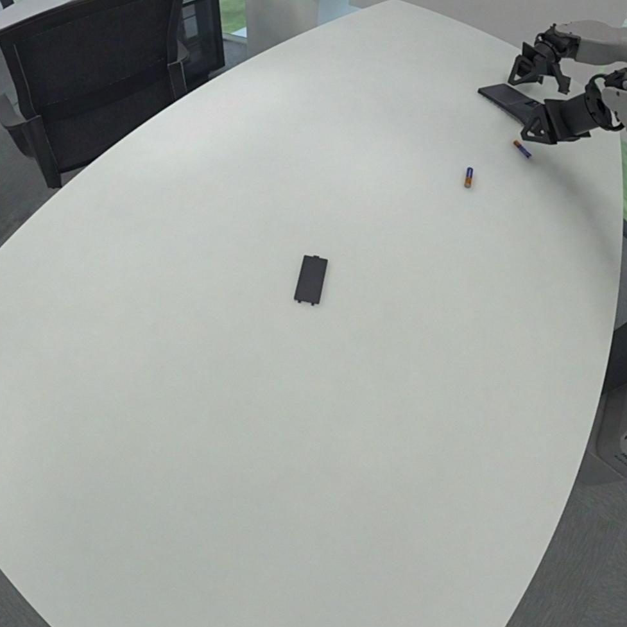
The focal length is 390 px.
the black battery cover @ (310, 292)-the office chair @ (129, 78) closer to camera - The black battery cover
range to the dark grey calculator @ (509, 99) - 67.3 cm
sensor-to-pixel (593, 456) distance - 91.6 cm
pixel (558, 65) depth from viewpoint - 45.5 cm
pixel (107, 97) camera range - 82.6 cm
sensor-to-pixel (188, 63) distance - 173.3 cm
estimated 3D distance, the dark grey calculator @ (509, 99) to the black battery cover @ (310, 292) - 65.3 cm
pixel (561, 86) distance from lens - 45.5 cm
